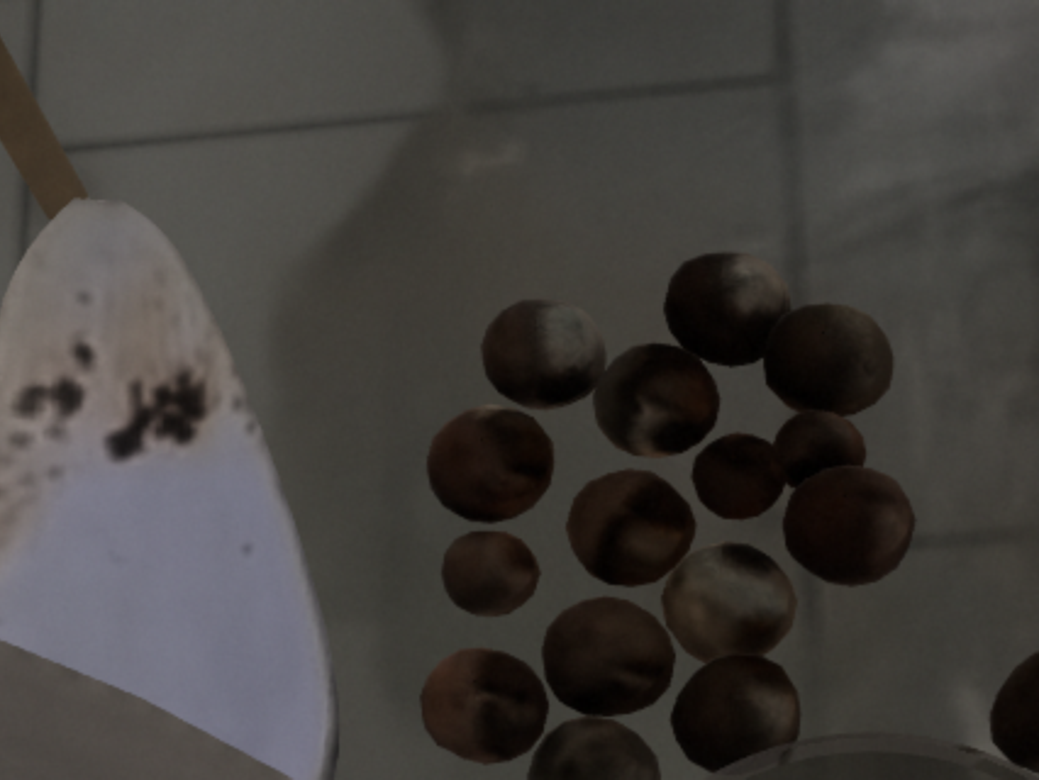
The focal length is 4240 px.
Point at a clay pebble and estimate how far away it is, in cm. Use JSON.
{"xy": [471, 449], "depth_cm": 76.9}
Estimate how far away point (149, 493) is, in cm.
79.8
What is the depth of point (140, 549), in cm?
79.3
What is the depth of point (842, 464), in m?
0.76
